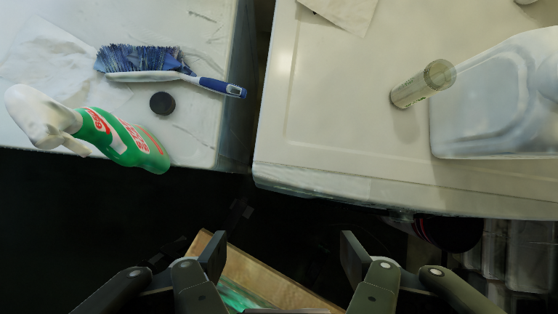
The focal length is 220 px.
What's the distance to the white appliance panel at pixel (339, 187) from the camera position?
41.3 centimeters

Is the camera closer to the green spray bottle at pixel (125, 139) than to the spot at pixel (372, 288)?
no

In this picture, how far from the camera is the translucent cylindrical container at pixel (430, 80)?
32.6 centimeters

